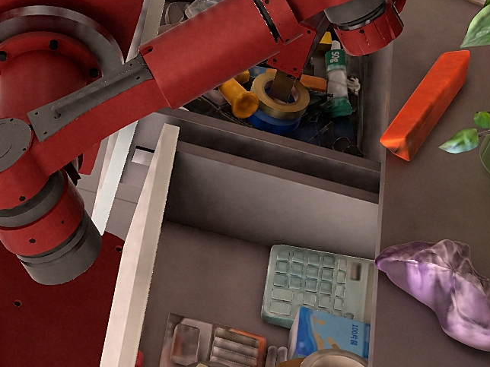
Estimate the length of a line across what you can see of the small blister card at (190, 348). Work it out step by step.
Actual size ≈ 4.8 cm
Opposite edges: (163, 343), (206, 352)
Size in pixels = √((206 - 163)² + (352 - 343)²) = 44 px
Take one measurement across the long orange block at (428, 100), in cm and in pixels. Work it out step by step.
Actual size ≈ 4.3 cm
Opposite edges: (414, 90), (444, 111)
Size in pixels = √((444 - 414)² + (111 - 90)²) = 37 px
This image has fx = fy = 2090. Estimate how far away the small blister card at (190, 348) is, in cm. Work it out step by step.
Depth = focal length · actual size / size in pixels = 2090 · 4.8 / 44 = 228.0 cm
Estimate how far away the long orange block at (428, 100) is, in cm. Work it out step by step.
Depth = focal length · actual size / size in pixels = 2090 · 4.3 / 37 = 242.9 cm
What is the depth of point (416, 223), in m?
2.320
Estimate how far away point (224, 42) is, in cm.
205.1
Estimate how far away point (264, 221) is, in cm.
239.6
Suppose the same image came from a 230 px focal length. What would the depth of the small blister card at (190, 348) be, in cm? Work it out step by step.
Depth = focal length · actual size / size in pixels = 230 · 4.8 / 44 = 25.1 cm
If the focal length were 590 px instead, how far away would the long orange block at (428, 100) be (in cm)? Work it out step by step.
Depth = focal length · actual size / size in pixels = 590 · 4.3 / 37 = 68.6 cm
